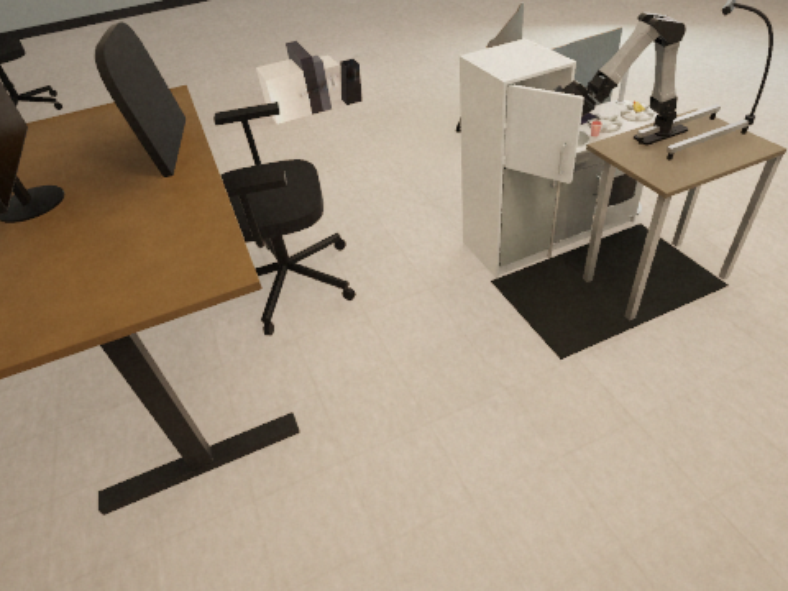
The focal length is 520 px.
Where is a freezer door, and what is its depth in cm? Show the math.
Location: (549, 119)
Edges: (534, 175), (546, 90)
Size in pixels = √((546 − 534)² + (175 − 90)²) = 86 px
True size ≈ 30.5 cm
Distance = focal length × true size / size in pixels = 520 × 30.5 / 86 = 184.4 cm
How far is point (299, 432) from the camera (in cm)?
184.2
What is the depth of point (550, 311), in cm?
215.4
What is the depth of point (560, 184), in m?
2.173
